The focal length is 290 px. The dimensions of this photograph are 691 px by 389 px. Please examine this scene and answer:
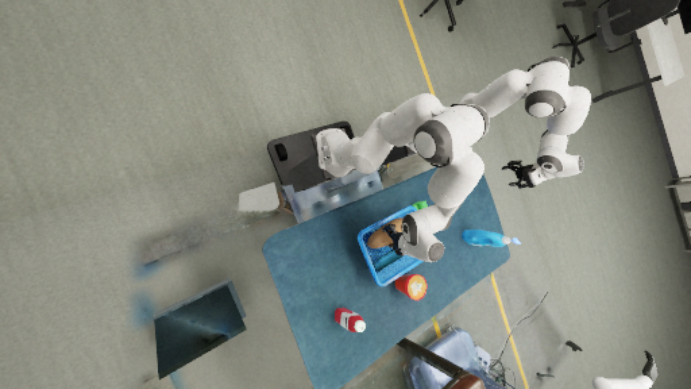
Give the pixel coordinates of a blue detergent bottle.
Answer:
(477, 241)

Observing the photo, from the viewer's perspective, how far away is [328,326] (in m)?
1.231

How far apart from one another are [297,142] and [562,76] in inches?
57.37

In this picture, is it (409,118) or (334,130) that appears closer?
(409,118)

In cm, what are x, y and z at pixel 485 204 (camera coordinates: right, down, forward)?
(85.9, 6.2, 176.7)

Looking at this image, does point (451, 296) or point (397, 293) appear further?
point (451, 296)

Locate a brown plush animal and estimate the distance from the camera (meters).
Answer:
[379, 237], 1.264 meters

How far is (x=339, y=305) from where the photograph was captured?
1.263 m

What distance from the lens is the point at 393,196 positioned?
145.9 centimetres

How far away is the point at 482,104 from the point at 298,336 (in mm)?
1166

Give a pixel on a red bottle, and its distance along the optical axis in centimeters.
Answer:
(348,318), 113.7 centimeters

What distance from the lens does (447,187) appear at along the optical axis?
0.763 meters

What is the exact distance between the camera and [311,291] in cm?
121.3

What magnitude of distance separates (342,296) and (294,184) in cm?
72.6

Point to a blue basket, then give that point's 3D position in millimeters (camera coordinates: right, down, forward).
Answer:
(394, 272), at (226, 356, 1317)

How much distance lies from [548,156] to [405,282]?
0.812 meters

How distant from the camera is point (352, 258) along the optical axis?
1318mm

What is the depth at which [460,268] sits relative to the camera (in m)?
1.617

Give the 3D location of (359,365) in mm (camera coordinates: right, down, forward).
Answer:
(63, 758, 1276)

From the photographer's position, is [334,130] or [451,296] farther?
[451,296]

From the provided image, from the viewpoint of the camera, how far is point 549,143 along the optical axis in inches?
47.98
